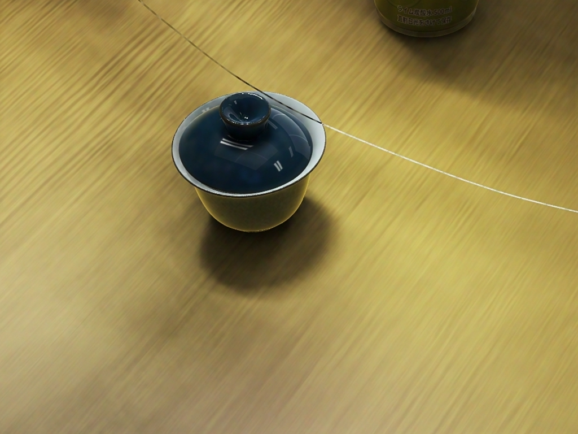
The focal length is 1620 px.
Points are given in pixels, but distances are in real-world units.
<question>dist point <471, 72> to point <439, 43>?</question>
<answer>Approx. 1.3 inches</answer>
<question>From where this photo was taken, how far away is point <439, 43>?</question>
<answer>Approx. 39.1 inches</answer>
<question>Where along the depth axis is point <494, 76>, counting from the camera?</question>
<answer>Approx. 38.1 inches</answer>
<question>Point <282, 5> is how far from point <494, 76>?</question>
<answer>Approx. 5.8 inches</answer>
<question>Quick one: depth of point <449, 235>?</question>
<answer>Approx. 34.5 inches</answer>
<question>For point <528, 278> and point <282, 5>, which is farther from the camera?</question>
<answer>Point <282, 5></answer>
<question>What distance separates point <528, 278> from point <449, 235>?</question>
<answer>Approx. 2.0 inches</answer>
